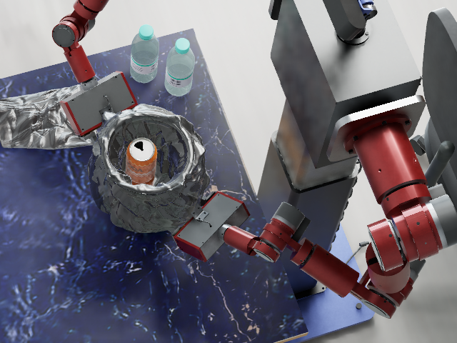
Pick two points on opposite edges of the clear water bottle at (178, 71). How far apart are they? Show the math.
Actual size ≈ 6.2 cm
Endpoints: (165, 70), (192, 73)
Size in the image = √((192 - 165)² + (73 - 70)²) = 27 px
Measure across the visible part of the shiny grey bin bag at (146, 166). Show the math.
Actual size ≈ 27.6 cm
Endpoints: (136, 105), (158, 231)
Size in the image = √((158 - 136)² + (231 - 105)²) = 128 px
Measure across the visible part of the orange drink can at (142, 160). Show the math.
Actual size ≈ 6.4 cm
Endpoints: (126, 159), (156, 161)
Size in the image = √((156 - 126)² + (161 - 159)²) = 30 px
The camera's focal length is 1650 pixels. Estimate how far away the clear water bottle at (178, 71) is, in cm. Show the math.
Depth = focal length · actual size / size in the image = 1650 · 6.2 / 27 = 378.9 cm
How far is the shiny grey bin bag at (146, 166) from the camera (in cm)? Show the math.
Depth = focal length · actual size / size in the image = 1650 · 27.6 / 128 = 355.8 cm
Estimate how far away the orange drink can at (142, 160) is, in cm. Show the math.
Depth = focal length · actual size / size in the image = 1650 · 6.4 / 30 = 352.0 cm
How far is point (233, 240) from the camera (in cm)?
349.3
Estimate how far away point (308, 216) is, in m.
3.927
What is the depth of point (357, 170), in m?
3.796
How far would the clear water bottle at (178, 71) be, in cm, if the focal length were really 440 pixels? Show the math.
Depth = focal length · actual size / size in the image = 440 · 6.2 / 27 = 101.0 cm
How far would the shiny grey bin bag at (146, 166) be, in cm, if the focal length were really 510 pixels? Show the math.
Depth = focal length · actual size / size in the image = 510 · 27.6 / 128 = 110.0 cm
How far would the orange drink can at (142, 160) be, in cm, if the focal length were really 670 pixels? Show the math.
Depth = focal length · actual size / size in the image = 670 · 6.4 / 30 = 142.9 cm
